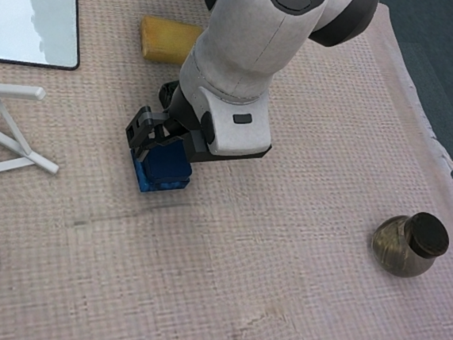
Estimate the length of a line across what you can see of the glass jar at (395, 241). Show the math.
True size: about 8.8 cm
Edges: (383, 222), (416, 276)
Size in the image = sqrt((416 - 383)^2 + (276 - 222)^2) = 63 px
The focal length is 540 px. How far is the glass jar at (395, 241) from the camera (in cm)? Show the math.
Distance from the camera = focal length * true size / size in the image = 540 * 8.8 / 63 = 75.4 cm
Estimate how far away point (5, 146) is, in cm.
69.3
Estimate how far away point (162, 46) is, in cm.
83.8
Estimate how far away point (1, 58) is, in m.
0.75
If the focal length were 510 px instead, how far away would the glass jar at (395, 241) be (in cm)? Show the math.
Distance from the camera = focal length * true size / size in the image = 510 * 8.8 / 63 = 71.2 cm
